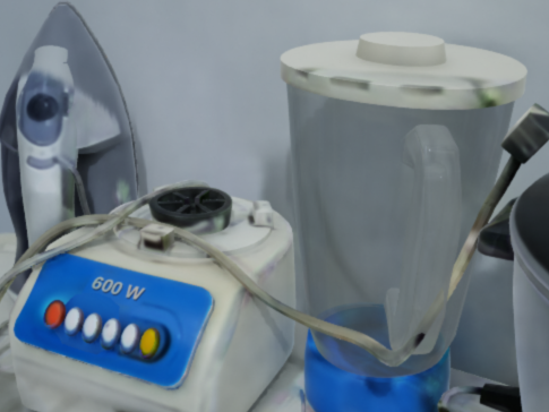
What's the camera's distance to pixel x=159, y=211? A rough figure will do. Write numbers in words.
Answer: Forty-six centimetres
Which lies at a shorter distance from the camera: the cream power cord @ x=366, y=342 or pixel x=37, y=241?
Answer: The cream power cord @ x=366, y=342
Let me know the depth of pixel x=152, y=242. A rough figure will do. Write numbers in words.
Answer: Forty-four centimetres
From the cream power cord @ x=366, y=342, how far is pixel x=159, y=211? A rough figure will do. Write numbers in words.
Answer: Eighteen centimetres
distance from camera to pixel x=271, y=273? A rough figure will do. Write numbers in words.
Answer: Forty-four centimetres
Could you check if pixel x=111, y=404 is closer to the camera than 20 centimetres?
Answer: No
